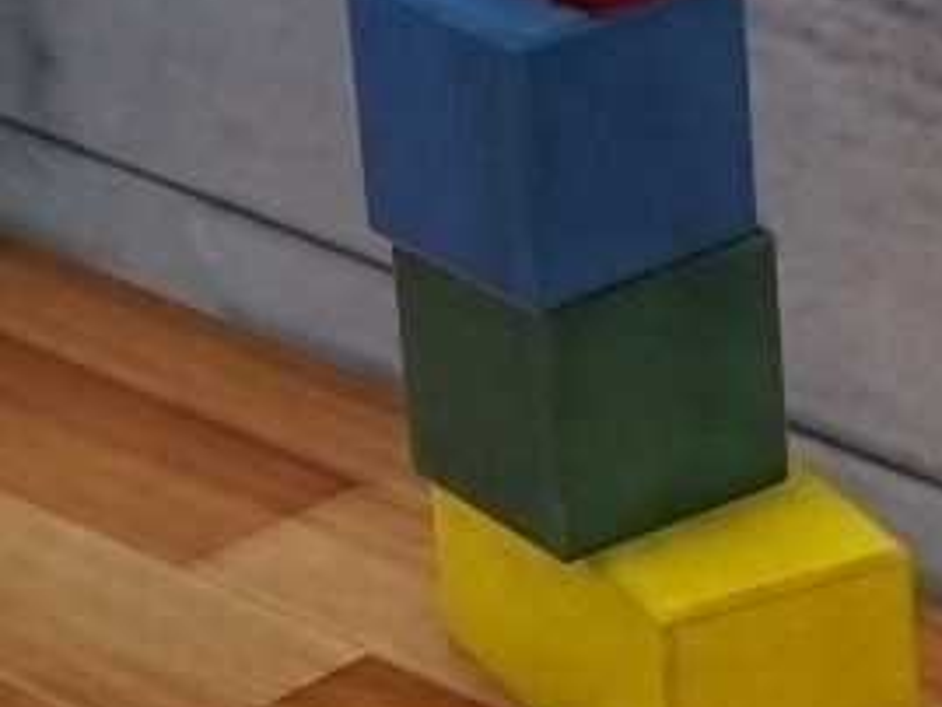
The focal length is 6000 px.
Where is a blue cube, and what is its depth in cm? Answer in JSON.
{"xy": [513, 162], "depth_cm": 58.8}
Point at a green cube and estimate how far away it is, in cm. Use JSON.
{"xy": [492, 390], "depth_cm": 61.1}
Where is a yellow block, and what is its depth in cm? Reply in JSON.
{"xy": [688, 680], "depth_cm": 60.6}
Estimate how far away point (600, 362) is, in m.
0.603
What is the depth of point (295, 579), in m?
0.676
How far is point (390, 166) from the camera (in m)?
0.605
